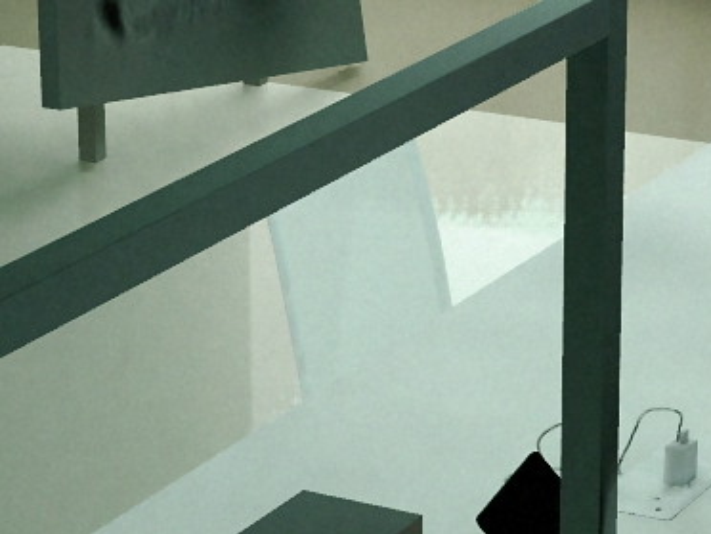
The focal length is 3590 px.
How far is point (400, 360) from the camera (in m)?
4.96
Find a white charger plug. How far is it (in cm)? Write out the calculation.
Location: (677, 456)
Edges: (680, 444), (680, 488)
Span in pixels = 488 - 444 = 44 px
Actual span: about 5.7 cm
Distance = focal length * actual span / span in pixels = 3590 * 5.7 / 44 = 465.1 cm
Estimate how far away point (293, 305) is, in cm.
531.2
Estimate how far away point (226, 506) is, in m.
4.46
